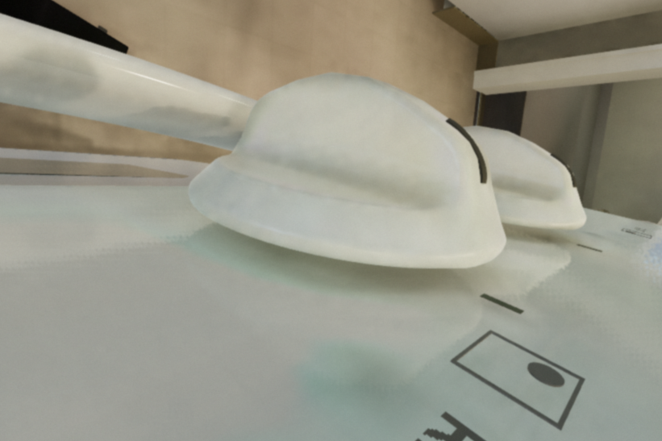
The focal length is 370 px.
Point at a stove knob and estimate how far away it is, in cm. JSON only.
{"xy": [393, 210], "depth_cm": 5.1}
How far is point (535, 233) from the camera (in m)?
0.117
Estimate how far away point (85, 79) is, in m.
0.107
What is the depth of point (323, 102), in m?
0.069
